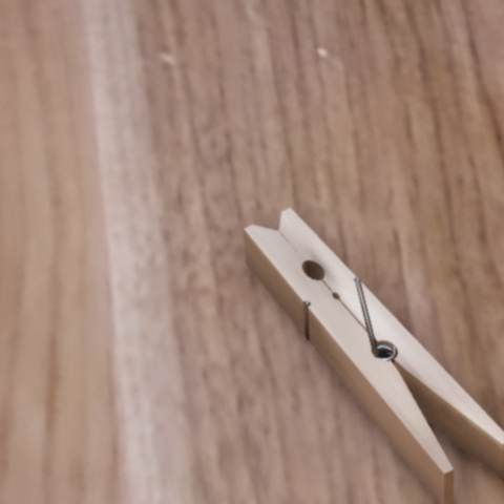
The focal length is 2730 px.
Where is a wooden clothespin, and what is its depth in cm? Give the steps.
Position in the image: (397, 359)
Endpoints: (341, 381), (405, 328)
Span in pixels = √((405 − 341)² + (381 − 328)²) = 83 px
Real span ≈ 1.6 cm
Distance = focal length × real span ÷ span in pixels = 2730 × 1.6 ÷ 83 = 52.6 cm
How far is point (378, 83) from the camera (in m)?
0.562
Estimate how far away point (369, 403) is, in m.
0.496
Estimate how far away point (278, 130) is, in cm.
55.3
